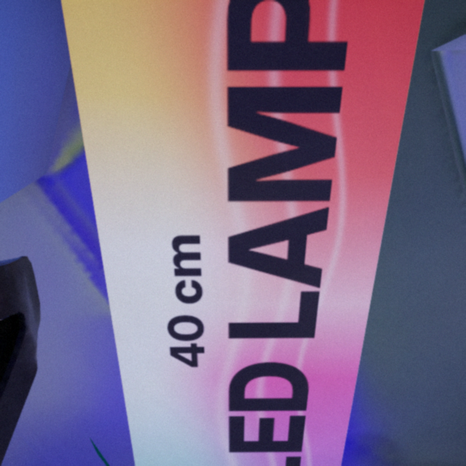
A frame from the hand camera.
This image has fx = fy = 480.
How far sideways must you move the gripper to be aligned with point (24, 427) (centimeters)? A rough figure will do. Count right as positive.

-11

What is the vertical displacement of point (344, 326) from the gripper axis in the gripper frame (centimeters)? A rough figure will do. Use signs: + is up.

-4

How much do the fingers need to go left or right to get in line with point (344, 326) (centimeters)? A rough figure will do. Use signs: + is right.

3

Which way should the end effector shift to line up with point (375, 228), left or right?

right

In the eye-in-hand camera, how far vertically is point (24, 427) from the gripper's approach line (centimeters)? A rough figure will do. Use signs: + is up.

-14

